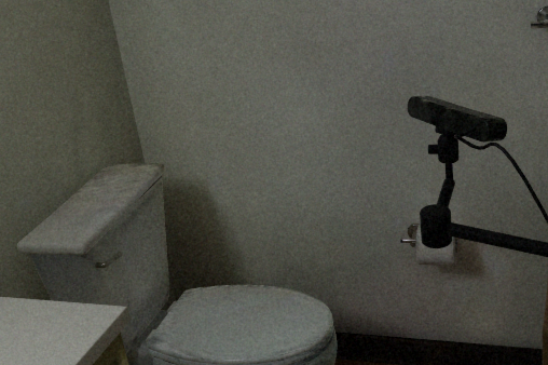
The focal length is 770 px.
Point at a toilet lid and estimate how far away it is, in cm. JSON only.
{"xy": [223, 326], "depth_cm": 208.9}
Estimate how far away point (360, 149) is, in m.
2.27
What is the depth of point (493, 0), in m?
1.96
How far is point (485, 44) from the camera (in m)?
2.02
